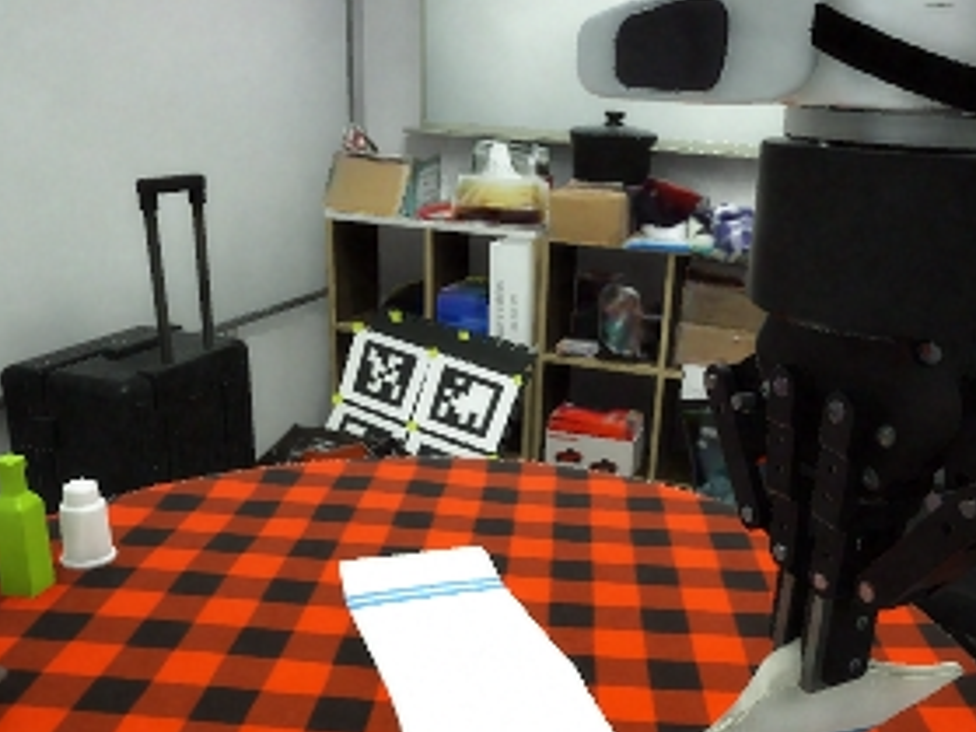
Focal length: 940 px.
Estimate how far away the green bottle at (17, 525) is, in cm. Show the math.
Actual size ≈ 12.1 cm
Edges: (8, 456), (28, 598)
Apparent size = sqrt((28 - 8)^2 + (598 - 456)^2) = 143 px
Depth = focal length * actual size / apparent size = 940 * 12.1 / 143 = 79.5 cm
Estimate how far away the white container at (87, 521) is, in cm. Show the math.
Actual size ≈ 7.8 cm
Edges: (87, 479), (87, 567)
Apparent size = 567 - 479 = 88 px
Depth = focal length * actual size / apparent size = 940 * 7.8 / 88 = 83.3 cm
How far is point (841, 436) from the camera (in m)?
0.267
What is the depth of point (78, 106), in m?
1.830
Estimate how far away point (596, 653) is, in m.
0.745
